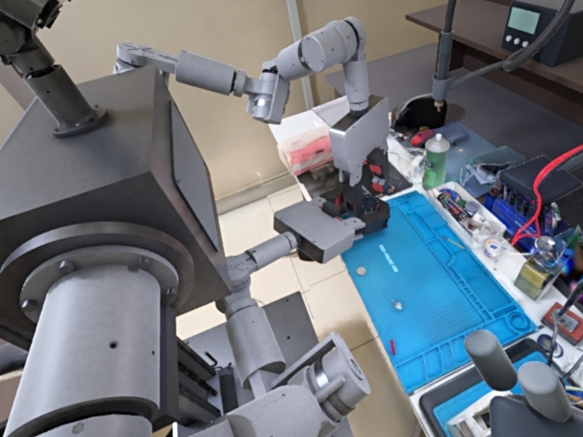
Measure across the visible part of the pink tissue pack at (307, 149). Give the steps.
True size ≈ 13.0 cm
Edges: (301, 134), (315, 167)
Size in pixels = √((315 − 301)² + (167 − 134)²) = 36 px
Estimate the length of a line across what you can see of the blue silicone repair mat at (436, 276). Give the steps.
True size ≈ 31.3 cm
Edges: (367, 311), (476, 257)
Size in pixels = √((476 − 367)² + (311 − 257)²) = 122 px
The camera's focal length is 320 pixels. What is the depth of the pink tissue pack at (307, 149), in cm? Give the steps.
Depth = focal length × true size ÷ size in pixels = 320 × 13.0 ÷ 36 = 115.6 cm
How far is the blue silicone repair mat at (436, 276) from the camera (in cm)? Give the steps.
Depth = focal length × true size ÷ size in pixels = 320 × 31.3 ÷ 122 = 82.1 cm
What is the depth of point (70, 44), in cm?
139.1
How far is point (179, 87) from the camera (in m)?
1.678
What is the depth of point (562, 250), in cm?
71.6
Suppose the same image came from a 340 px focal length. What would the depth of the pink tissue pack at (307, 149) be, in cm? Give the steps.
Depth = focal length × true size ÷ size in pixels = 340 × 13.0 ÷ 36 = 122.8 cm
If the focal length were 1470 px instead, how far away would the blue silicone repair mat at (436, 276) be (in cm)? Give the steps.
Depth = focal length × true size ÷ size in pixels = 1470 × 31.3 ÷ 122 = 377.1 cm
